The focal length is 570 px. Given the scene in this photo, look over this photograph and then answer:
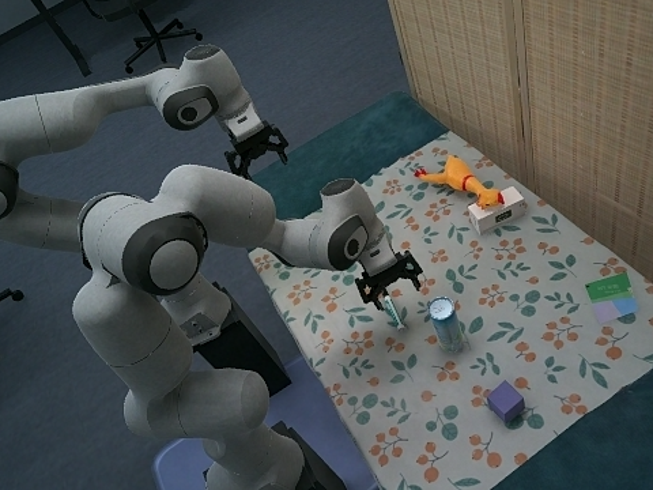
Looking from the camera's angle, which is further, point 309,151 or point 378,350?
point 309,151

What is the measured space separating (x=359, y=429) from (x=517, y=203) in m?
0.669

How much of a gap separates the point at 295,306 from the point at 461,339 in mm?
457

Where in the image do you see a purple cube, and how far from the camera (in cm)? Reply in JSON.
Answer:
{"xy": [510, 398], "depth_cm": 109.7}

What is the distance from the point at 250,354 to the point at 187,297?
308 millimetres

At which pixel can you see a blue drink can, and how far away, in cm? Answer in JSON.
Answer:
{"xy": [445, 327], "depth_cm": 117.5}

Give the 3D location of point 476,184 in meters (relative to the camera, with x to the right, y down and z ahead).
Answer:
(0.392, -0.158, 1.454)

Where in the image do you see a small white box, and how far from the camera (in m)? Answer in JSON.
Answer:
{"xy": [516, 204], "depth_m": 1.394}

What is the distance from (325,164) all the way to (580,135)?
77.1 centimetres

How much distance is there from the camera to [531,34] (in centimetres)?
131.9

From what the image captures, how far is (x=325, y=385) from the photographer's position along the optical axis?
1314mm

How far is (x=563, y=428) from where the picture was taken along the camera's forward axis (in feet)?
3.537

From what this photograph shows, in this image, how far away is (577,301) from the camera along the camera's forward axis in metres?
1.234

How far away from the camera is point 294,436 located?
49.64 inches

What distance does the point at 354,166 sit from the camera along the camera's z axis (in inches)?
69.64

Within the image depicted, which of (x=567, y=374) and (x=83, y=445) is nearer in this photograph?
(x=567, y=374)

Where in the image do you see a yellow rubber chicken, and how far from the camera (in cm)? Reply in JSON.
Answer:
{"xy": [450, 174], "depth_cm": 151.3}

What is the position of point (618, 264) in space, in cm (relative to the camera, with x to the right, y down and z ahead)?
(66.6, 4.5, 125.7)

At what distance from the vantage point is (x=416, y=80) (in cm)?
187.5

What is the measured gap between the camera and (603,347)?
3.772ft

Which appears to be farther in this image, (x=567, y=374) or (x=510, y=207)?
(x=510, y=207)

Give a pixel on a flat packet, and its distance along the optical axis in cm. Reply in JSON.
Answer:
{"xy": [611, 293], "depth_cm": 121.4}
